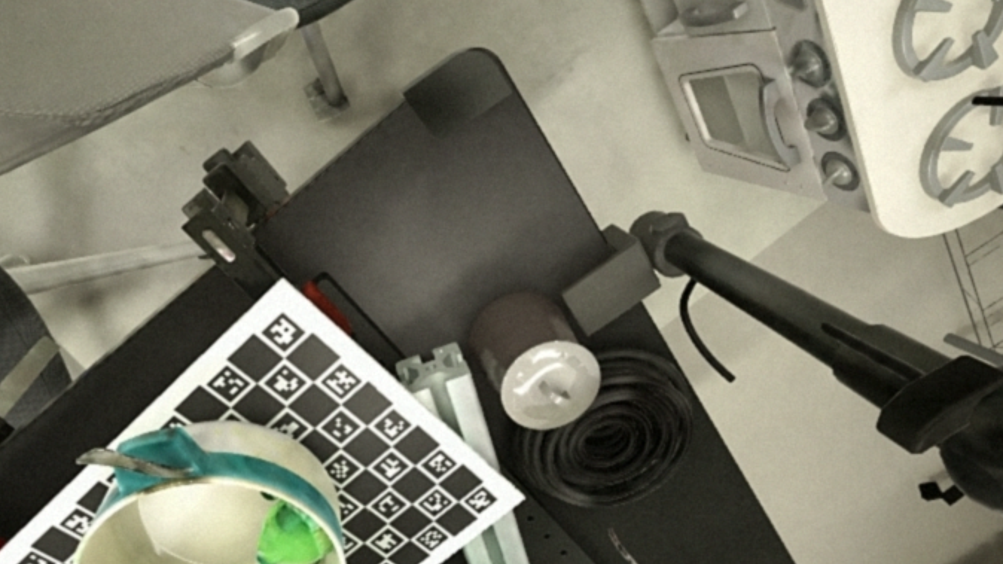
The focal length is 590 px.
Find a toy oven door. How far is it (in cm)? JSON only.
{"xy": [744, 140], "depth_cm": 92.3}
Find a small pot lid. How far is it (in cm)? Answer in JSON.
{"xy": [554, 398], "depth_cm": 30.7}
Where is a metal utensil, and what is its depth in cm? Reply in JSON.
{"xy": [101, 453], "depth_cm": 22.1}
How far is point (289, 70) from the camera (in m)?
0.974
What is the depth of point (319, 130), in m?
1.022
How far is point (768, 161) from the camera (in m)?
0.885
